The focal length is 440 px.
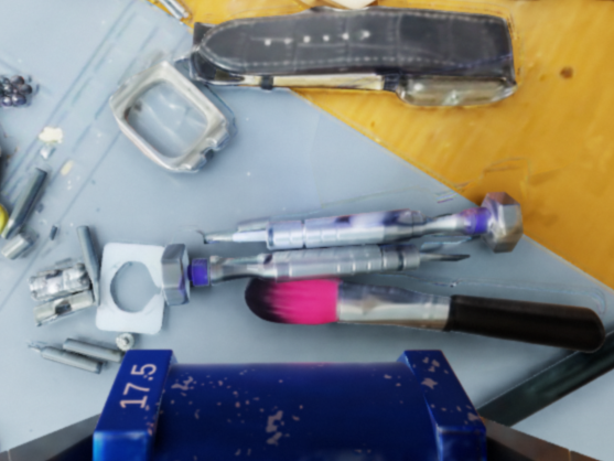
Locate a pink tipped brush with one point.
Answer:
(506, 318)

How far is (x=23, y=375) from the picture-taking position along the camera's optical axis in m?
0.149

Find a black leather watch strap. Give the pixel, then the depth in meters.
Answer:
[354, 55], 0.159 meters

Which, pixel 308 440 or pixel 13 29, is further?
pixel 13 29

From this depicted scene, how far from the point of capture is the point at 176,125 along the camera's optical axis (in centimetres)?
16.1

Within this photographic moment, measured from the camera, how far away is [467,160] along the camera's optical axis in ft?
0.573

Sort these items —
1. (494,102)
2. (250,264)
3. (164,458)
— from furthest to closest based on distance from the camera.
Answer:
1. (494,102)
2. (250,264)
3. (164,458)

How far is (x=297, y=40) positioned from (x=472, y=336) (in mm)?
125

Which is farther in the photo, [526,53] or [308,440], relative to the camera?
[526,53]

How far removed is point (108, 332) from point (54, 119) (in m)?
0.082

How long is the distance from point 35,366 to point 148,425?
104 millimetres

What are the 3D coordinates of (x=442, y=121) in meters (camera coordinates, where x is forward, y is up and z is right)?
(0.175, 0.042, 0.052)

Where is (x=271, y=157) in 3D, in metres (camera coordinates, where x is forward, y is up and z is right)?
(0.166, 0.028, -0.014)

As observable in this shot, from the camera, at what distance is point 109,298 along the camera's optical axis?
0.500 feet

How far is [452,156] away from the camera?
0.571 feet

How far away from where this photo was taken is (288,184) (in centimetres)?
16.6

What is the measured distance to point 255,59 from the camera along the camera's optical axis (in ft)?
0.516

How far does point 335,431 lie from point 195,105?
122 millimetres

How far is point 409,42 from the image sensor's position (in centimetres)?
16.1
